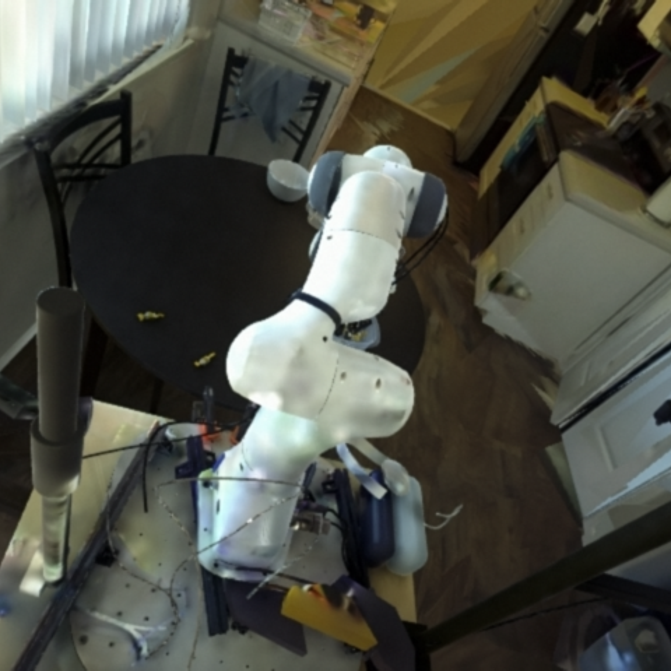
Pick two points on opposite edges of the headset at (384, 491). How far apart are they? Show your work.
Real span ≈ 23.4 cm
Edge pixels: (373, 446), (405, 575)
Span in the image = √((405 - 373)² + (575 - 446)²) = 133 px
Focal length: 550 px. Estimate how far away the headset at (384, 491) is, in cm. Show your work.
Depth = focal length × real span / span in the image = 550 × 23.4 / 133 = 96.8 cm
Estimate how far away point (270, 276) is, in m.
1.583
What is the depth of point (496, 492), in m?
2.360
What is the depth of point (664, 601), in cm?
67.3
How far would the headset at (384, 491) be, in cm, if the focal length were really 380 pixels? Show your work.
Depth = focal length × real span / span in the image = 380 × 23.4 / 133 = 66.9 cm
